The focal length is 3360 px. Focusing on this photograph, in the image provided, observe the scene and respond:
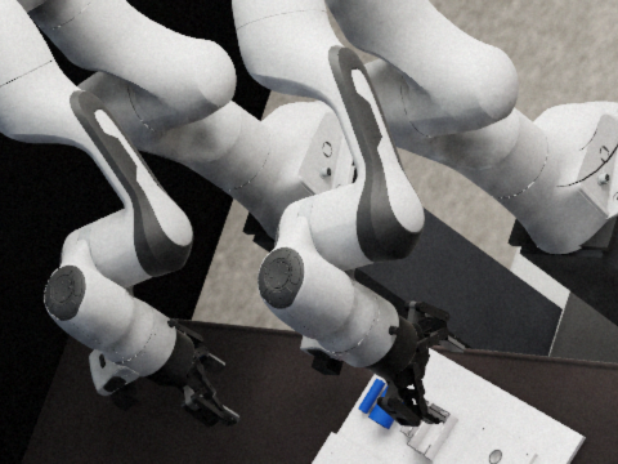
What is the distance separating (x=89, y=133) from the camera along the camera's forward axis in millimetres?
4279

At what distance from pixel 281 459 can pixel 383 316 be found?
0.748 metres

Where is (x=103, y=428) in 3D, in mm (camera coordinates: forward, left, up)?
(4902, 300, -287)

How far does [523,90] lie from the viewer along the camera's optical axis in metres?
5.774

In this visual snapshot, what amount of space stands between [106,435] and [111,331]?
0.638 m

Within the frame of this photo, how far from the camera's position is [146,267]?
14.080 feet

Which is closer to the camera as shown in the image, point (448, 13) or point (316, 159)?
point (316, 159)

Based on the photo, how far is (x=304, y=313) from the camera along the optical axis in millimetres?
3869

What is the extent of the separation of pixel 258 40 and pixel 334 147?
87.5 cm

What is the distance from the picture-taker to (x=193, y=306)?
6042mm

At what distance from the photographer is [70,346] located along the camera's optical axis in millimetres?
5027

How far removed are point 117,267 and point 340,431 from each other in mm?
467

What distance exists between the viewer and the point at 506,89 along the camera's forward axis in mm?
4198

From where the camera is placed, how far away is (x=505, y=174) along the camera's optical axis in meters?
4.347

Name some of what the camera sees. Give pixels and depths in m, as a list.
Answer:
- thin blue cylinder (377, 383): 4.567 m

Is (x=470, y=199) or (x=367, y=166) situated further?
(x=470, y=199)

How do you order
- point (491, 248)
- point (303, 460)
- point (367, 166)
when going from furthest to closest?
point (491, 248)
point (303, 460)
point (367, 166)

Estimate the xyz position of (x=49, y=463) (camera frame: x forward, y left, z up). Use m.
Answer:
(4.942, 0.382, -0.341)
